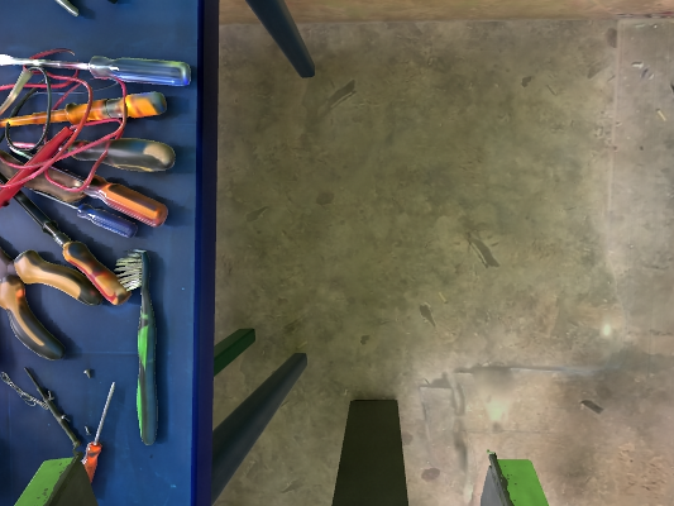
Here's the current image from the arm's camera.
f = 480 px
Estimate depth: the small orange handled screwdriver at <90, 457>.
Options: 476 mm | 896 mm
476 mm
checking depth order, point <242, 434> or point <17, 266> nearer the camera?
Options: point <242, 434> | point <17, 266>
point <17, 266>
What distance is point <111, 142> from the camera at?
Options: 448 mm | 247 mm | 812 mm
448 mm
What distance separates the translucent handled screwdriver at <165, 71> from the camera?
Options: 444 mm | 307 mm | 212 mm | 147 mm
444 mm
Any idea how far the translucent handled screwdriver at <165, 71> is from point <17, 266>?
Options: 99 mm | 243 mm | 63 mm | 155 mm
243 mm
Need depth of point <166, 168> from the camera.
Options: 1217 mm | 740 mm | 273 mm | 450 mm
450 mm
